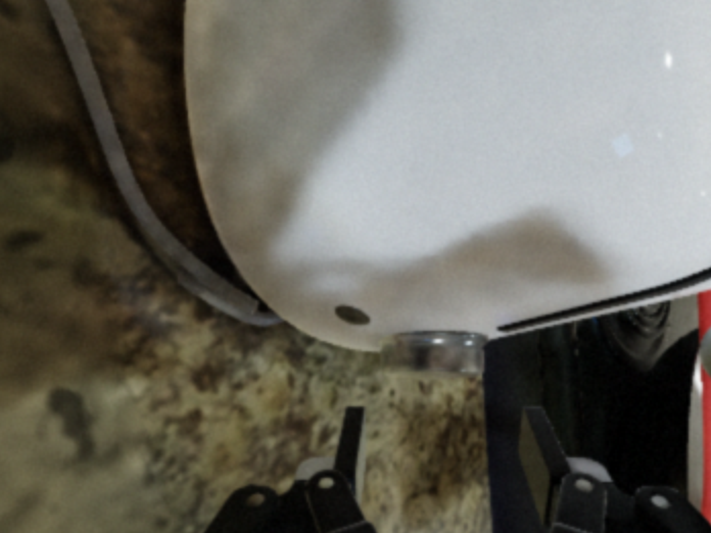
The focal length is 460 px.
1. Any idea how far the spot at pixel (550, 241) is from the spot at pixel (491, 207)? Use centimetres.
1.7 cm
2. Is the spot at pixel (137, 485) or is the spot at pixel (491, 207) the farther one from the camera?
the spot at pixel (137, 485)
3. If I'm looking through this camera, how far away is the spot at pixel (350, 511)? Use centimetres.
11.5 cm
4. Tell me: the spot at pixel (550, 241) or the spot at pixel (571, 58), which is nearer the camera?
the spot at pixel (571, 58)
5. The spot at pixel (60, 160) is how far from the camera? Use centimetres.
18.4 cm
6. Along the viewing direction, how far away is the spot at pixel (524, 66)? Use centimetres.
8.9 cm
